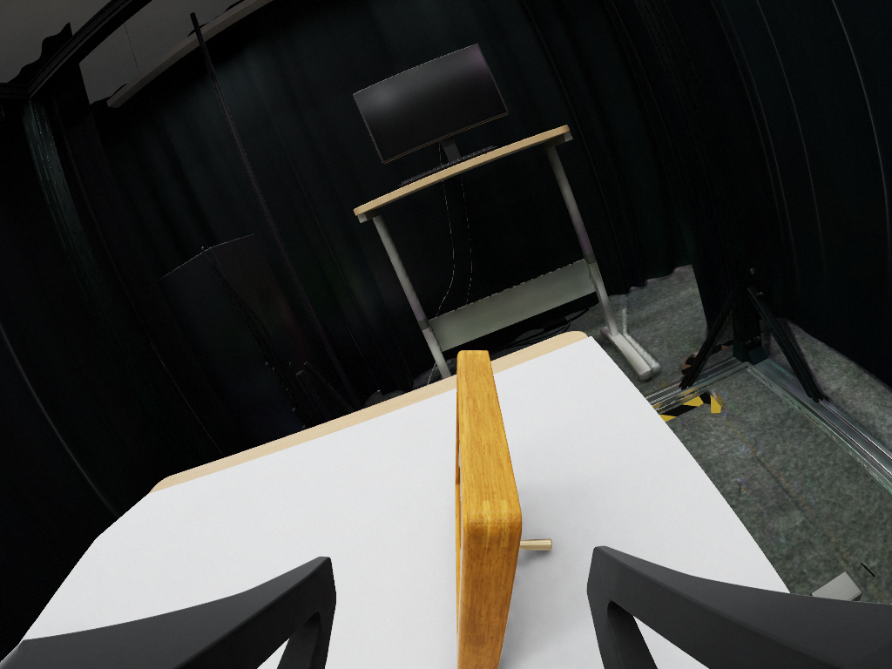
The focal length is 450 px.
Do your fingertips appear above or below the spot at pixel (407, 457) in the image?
below
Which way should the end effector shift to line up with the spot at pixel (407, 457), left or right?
left
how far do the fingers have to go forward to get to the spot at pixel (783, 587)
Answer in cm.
5.1 cm
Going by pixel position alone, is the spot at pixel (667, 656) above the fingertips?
no
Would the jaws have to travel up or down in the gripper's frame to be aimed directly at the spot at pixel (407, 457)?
down
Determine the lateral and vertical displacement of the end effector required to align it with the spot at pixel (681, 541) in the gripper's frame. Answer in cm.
13.4 cm right, 7.8 cm down
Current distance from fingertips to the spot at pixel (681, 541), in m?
0.192 m
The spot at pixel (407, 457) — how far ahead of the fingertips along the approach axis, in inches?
12.9 in
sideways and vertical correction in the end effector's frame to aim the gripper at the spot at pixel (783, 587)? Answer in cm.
16.6 cm right, 7.7 cm down
